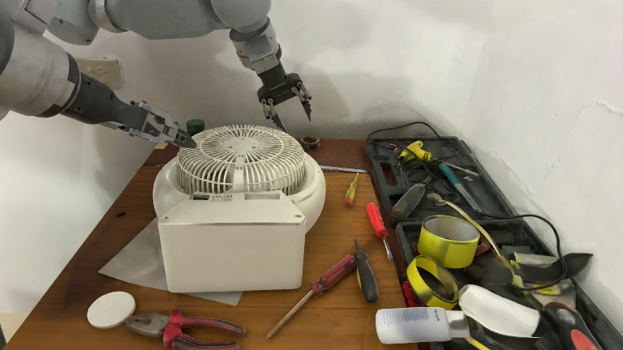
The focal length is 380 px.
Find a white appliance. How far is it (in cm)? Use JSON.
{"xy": [238, 247], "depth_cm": 48.8}
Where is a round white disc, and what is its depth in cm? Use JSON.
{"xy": [111, 303], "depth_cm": 50.1}
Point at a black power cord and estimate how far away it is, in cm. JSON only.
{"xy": [522, 289], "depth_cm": 52.9}
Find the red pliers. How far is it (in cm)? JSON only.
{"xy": [156, 329], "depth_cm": 46.2}
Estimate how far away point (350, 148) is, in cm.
95.8
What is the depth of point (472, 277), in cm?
58.1
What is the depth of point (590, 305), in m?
0.508
